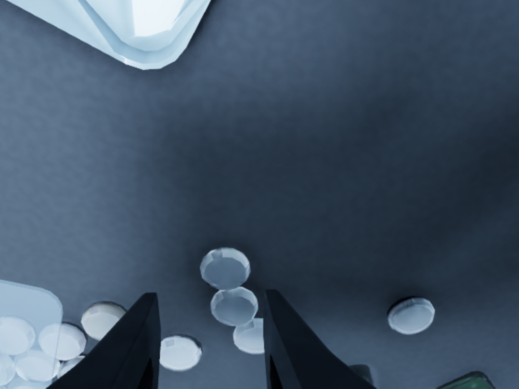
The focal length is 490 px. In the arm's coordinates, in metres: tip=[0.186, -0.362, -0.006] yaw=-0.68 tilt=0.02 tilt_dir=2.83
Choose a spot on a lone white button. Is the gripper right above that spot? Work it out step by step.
Lone white button: at (411, 317)
Spot straight below the gripper: (213, 269)
Gap right in the image ≈ 0.056 m
Gap up in the image ≈ -0.019 m
Image right, in the arm's axes = (cos(yaw), sin(yaw)) = (cos(-0.68), sin(-0.68)) = (0.778, -0.629)
Image up, in the arm's axes = (-sin(yaw), cos(yaw)) = (0.629, 0.778)
Move = gap right × image right + gap up × image up = 0.056 × (0.778, -0.629) + (-0.019) × (0.629, 0.778) = (0.032, -0.050) m
Target = tip + move = (0.186, -0.362) + (0.032, -0.050) = (0.218, -0.412) m
Distance to move = √(0.032² + (-0.050)²) = 0.059 m
Lined up (within 0.02 m)? 0.059 ≥ 0.02, so no
